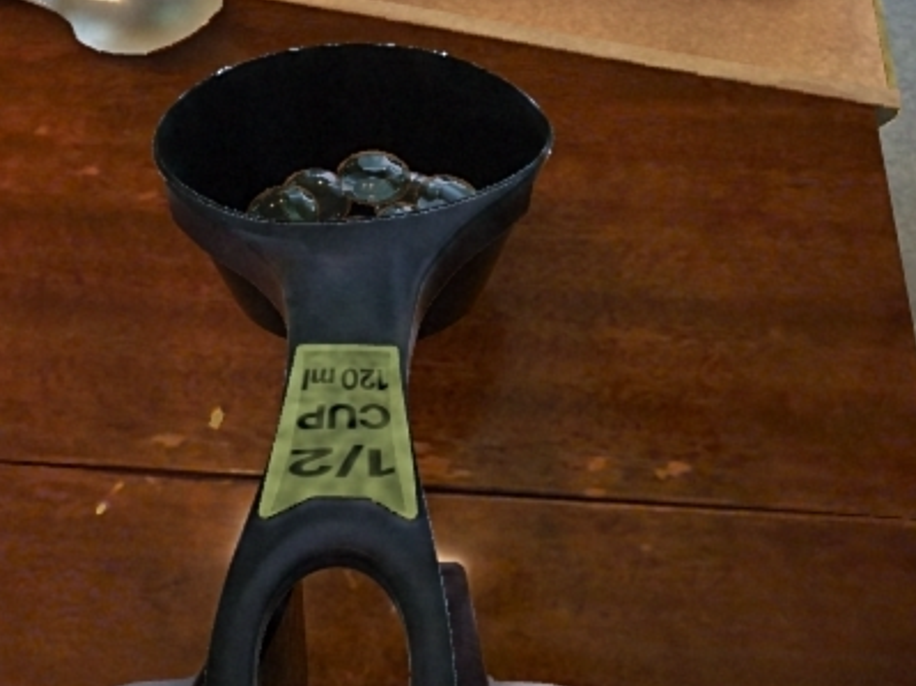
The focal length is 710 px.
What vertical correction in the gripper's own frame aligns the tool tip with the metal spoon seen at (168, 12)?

up: 140 mm

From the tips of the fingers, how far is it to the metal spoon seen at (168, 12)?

231 mm

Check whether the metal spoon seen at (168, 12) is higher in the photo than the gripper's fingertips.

yes

